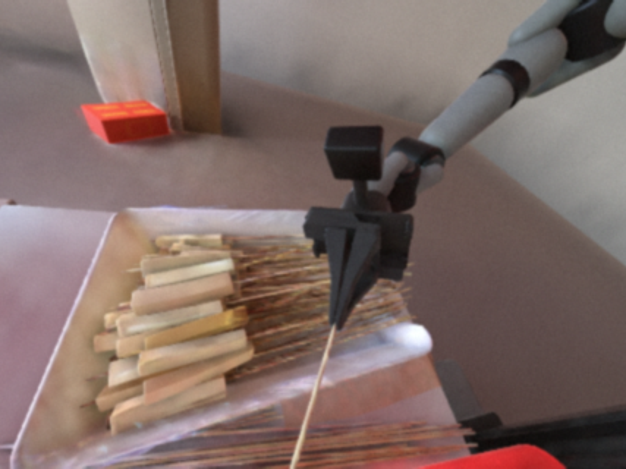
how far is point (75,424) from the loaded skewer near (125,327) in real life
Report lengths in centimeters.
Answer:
7.4
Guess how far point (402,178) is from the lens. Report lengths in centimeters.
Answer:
25.8
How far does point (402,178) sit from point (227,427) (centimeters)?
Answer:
32.3
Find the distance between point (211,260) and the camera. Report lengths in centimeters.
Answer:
28.3
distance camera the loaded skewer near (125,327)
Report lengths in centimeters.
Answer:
23.0
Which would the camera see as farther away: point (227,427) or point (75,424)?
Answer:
point (227,427)
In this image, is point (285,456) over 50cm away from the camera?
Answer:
no
